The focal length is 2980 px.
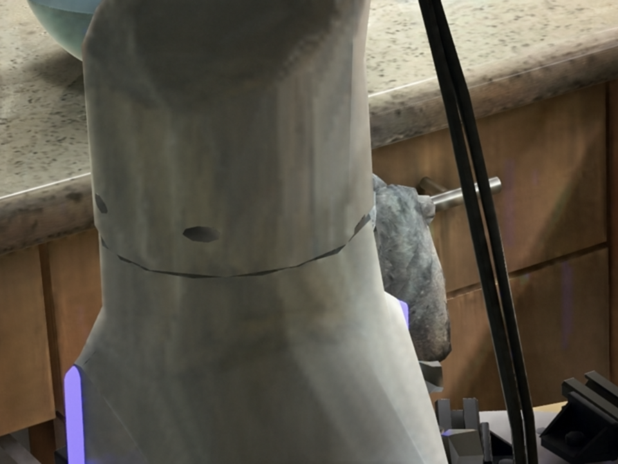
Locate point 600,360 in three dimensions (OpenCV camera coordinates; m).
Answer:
(0.207, 0.091, 2.113)

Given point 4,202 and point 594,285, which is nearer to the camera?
point 4,202

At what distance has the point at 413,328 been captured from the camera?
6.350ft

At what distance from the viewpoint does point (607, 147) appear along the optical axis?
2049mm

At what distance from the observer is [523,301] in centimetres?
205.5

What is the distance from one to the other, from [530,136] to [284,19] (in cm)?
90.4

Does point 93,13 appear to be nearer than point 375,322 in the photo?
No

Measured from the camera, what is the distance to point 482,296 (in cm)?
203.5

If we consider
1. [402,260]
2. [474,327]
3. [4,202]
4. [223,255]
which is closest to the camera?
[223,255]

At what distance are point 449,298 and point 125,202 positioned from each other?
2.926 ft

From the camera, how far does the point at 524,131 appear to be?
200.4 cm

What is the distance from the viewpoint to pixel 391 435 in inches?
45.04

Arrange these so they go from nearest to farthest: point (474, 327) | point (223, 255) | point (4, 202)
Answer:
point (223, 255) < point (4, 202) < point (474, 327)

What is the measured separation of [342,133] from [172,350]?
10.7 centimetres

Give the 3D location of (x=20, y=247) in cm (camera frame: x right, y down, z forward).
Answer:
(-17.3, 0.9, 178.7)

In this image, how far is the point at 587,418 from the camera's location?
4.481 feet

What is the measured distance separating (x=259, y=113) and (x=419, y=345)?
0.843 metres

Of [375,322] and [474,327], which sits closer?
[375,322]

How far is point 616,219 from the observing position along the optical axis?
2073 millimetres

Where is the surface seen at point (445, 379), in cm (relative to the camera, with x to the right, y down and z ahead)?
(9.4, 10.1, 204.5)

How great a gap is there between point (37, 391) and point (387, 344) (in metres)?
0.732

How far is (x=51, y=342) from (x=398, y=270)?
22.8 cm

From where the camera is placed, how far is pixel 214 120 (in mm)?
1113
